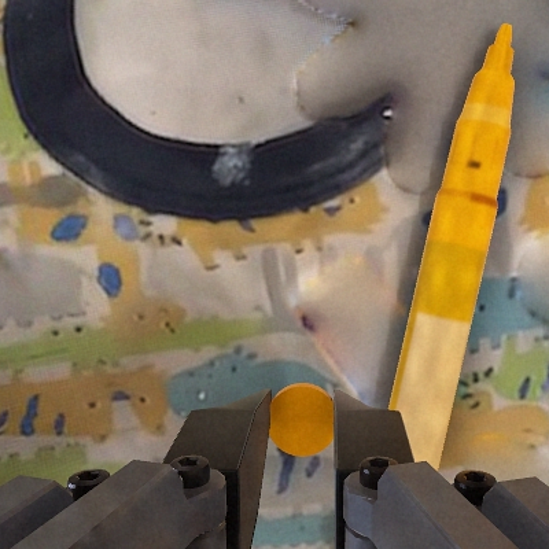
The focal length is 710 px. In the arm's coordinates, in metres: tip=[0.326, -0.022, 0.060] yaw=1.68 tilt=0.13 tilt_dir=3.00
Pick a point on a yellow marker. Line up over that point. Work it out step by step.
Yellow marker: at (471, 195)
Spot straight below the gripper: (303, 375)
Offset right in the picture ≈ 0.044 m
Offset up in the picture ≈ 0.050 m
Picture right, in the arm's axes = (cos(yaw), sin(yaw)) = (cos(1.68), sin(1.68)) = (-0.109, 0.994)
Picture up, in the arm's axes = (-sin(yaw), cos(yaw)) = (-0.994, -0.109)
Move = offset right × picture right + offset up × picture up = 0.044 × (-0.109, 0.994) + 0.050 × (-0.994, -0.109) = (-0.054, 0.038) m
Goal = tip + move = (0.326, -0.022) + (-0.054, 0.038) = (0.272, 0.016) m
Distance to move = √((-0.054)² + 0.038²) = 0.066 m
Already lined up (within 0.02 m)? 0.066 ≥ 0.02, so no
